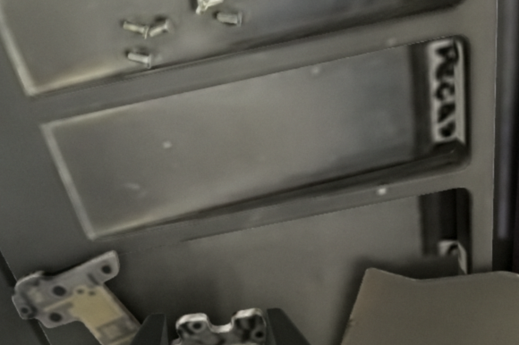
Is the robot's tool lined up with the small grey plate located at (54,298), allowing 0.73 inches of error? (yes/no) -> no
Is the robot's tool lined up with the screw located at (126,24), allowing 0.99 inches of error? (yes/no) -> no
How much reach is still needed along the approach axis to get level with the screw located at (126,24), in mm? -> 6
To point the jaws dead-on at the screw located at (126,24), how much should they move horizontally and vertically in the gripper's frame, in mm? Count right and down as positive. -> (-12, -59)
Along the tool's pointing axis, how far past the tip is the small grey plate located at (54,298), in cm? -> 0.5
